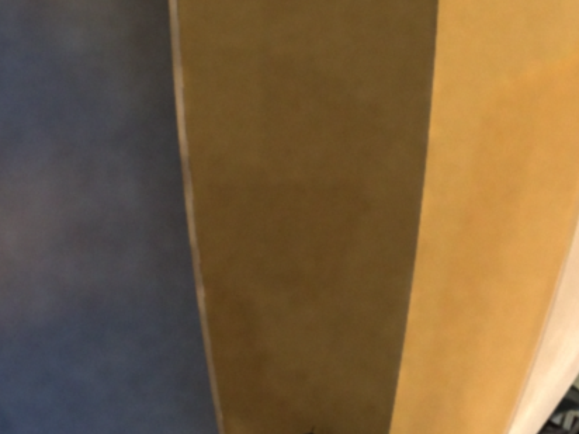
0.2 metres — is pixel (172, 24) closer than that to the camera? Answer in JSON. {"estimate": true}
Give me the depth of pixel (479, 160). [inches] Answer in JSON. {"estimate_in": 3.0}
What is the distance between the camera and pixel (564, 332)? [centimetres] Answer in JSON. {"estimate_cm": 20.2}
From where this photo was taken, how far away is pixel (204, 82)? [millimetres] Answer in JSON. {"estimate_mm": 90}
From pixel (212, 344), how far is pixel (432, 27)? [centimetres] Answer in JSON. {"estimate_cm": 9.2}
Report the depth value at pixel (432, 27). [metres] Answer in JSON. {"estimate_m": 0.058}
